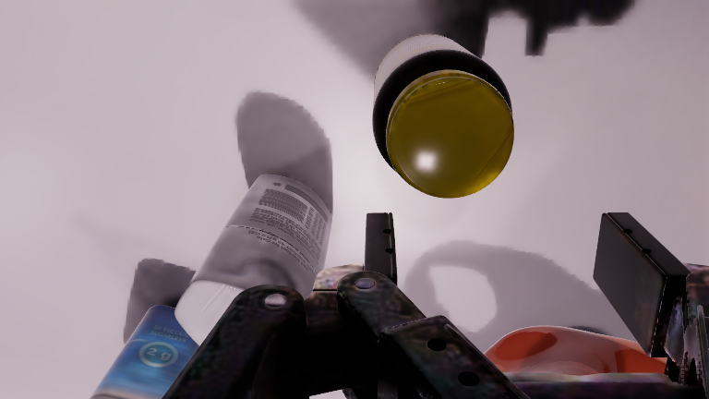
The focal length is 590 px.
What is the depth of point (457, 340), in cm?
9.5
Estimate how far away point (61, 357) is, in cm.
34.6
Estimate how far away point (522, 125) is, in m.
0.289
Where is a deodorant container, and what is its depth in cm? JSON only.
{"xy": [301, 220], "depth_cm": 26.2}
